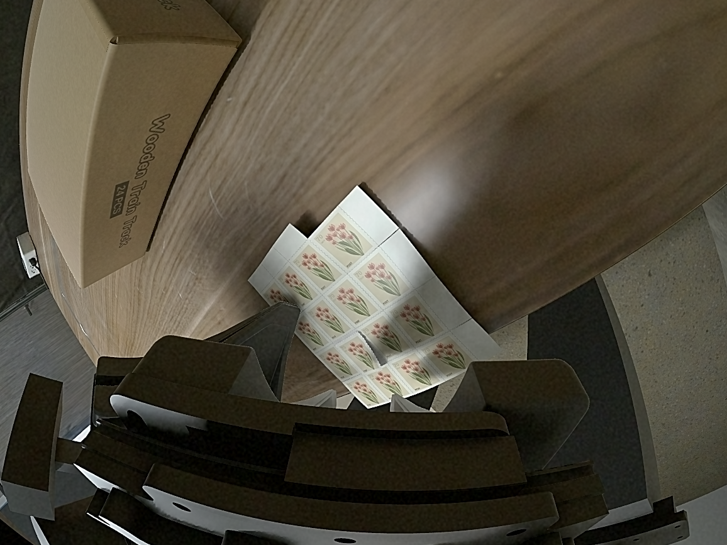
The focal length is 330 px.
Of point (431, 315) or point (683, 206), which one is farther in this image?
point (431, 315)

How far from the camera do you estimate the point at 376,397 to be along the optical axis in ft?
0.631

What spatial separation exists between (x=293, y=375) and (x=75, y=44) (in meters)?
0.238

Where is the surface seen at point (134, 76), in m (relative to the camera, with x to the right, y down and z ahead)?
(-0.091, -0.077, 0.092)

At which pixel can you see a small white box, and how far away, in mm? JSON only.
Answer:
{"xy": [28, 264], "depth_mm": 607}

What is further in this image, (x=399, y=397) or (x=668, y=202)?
(x=399, y=397)

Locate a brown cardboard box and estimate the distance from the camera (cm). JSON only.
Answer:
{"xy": [93, 124], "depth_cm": 9.5}

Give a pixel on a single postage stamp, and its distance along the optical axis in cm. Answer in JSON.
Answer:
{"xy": [356, 352], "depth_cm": 18.0}

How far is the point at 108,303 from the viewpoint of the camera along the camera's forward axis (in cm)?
37.4

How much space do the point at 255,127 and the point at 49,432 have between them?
0.197 meters

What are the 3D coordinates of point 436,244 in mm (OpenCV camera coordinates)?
(31, -12, 136)

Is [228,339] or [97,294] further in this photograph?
[97,294]

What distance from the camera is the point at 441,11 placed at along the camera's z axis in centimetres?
9.1

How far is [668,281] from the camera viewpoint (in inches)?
29.89

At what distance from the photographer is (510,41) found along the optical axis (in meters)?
0.087

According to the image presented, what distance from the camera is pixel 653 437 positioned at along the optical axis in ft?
3.265

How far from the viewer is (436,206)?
129 mm

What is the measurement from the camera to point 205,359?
48 millimetres

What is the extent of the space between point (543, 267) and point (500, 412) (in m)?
0.097

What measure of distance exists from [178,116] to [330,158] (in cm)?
8.5
